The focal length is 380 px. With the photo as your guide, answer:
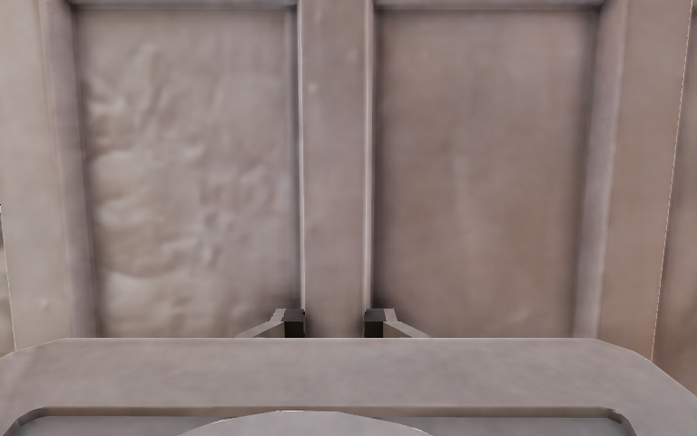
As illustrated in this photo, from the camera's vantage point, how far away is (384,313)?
0.560 feet

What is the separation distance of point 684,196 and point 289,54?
19.5 cm

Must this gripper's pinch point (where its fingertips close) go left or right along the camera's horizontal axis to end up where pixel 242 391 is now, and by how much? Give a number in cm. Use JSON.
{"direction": "left", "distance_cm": 2.1}

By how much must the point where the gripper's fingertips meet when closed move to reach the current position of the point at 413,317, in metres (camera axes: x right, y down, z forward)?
(0.038, -0.001, 0.003)

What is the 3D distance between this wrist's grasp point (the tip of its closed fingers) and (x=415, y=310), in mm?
39

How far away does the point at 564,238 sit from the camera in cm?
18.1

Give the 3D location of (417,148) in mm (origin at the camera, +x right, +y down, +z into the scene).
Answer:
(32, -32, 176)

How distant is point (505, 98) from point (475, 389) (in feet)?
0.422

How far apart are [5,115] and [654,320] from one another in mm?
298

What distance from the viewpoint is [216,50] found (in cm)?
17.0

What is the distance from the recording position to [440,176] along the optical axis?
0.177 meters

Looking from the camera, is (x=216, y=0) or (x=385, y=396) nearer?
(x=385, y=396)

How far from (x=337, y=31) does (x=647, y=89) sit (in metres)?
0.132

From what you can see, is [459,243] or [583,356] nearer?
[583,356]

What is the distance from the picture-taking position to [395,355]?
117 mm

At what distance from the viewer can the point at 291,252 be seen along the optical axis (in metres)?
0.182

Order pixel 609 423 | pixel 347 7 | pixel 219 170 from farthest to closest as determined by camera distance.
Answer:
1. pixel 219 170
2. pixel 347 7
3. pixel 609 423

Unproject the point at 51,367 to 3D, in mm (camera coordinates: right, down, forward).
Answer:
(-86, 43, 111)

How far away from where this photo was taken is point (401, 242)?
18.1cm

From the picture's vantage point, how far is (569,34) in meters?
0.169

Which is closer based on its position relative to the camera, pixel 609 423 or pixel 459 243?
pixel 609 423

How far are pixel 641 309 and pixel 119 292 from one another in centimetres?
24.3

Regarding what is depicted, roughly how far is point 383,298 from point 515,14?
0.142m

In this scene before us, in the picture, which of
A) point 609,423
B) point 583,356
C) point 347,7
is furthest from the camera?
point 347,7

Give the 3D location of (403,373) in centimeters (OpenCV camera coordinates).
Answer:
(1.6, 4.4, 10.8)

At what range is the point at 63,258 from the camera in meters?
0.169
